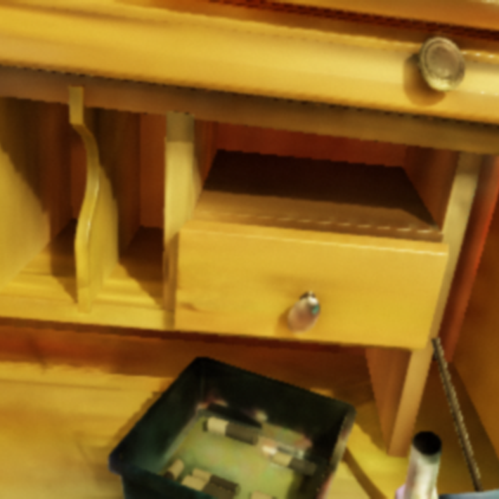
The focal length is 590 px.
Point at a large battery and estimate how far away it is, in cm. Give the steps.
Location: (252, 435)
Edge pixels: (208, 423), (257, 439)
Size in the image = √((257 − 208)² + (439 − 423)²) = 52 px
Real size ≈ 5.1 cm
Depth = focal length × real size / size in the image = 590 × 5.1 / 52 = 57.9 cm
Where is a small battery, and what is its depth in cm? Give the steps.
Location: (194, 473)
Edge pixels: (194, 470), (240, 491)
Size in the image = √((240 − 194)² + (491 − 470)²) = 51 px
Real size ≈ 4.5 cm
Depth = focal length × real size / size in the image = 590 × 4.5 / 51 = 52.1 cm
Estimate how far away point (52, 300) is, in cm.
46.8
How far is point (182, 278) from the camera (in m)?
0.444
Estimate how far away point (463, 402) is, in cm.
64.9
